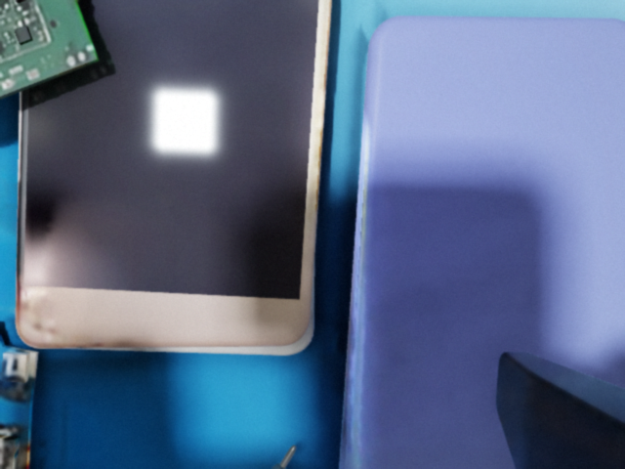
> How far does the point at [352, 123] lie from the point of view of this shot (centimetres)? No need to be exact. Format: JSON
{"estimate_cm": 16}
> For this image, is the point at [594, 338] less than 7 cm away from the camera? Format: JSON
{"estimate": false}
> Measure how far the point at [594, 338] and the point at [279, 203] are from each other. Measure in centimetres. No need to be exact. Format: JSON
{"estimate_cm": 8}
